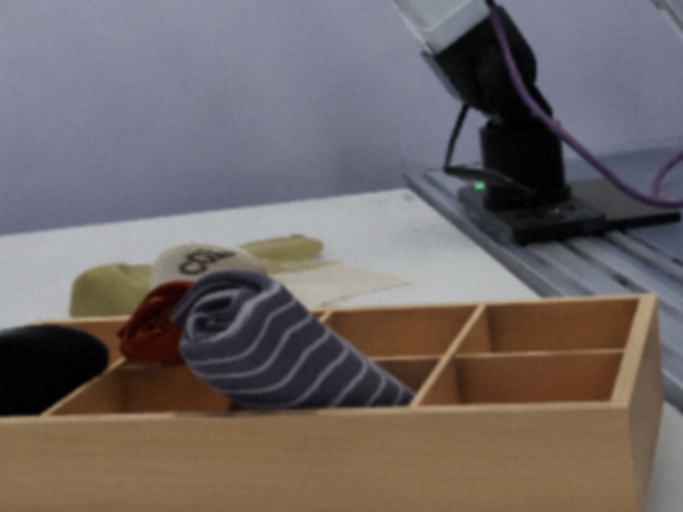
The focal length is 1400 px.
Operator: Roughly how far is the striped rolled cloth located at (236, 356) from the spot at (47, 27) in the actual scene? (in cm)
Robot: about 85.2 cm
Operator: I want the one farther from the camera, the light wooden box located at (529, 392) or the spot at (47, 27).
Robot: the spot at (47, 27)
Operator: How far is the striped rolled cloth located at (236, 356) from me, looking through this camera? (in cm)
Robot: about 51.0 cm
Operator: camera to the spot at (461, 223) distance pls
(in cm)
Robot: about 111.6 cm
Operator: Compute the depth of the spot at (531, 173) in camera coordinates. (in cm)
Robot: about 104.3 cm
Operator: The spot at (147, 484) — depth? (in cm)
Robot: about 53.7 cm
Operator: Which is the closer of the two, the spot at (471, 310) or the spot at (485, 77)?
Robot: the spot at (471, 310)
